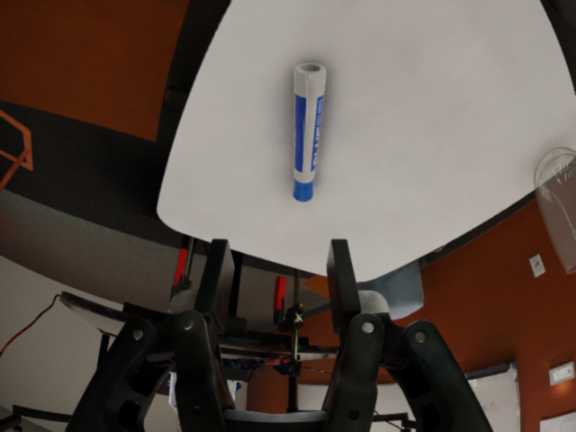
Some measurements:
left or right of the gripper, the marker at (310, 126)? With the gripper as reference, the marker at (310, 126) sits to the right.
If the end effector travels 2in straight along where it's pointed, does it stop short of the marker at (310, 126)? Yes.
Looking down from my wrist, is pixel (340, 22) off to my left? No.
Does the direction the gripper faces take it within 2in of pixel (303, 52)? No.
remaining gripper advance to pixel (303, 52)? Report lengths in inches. Ignoring sideways offset, pixel (303, 52) is ahead of the fingertips along the tool axis by 3.2in.
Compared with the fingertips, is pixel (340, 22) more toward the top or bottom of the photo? Pixel (340, 22) is nearer the top of the photo than the fingertips.
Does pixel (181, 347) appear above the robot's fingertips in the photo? No.
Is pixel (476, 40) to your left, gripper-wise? No.
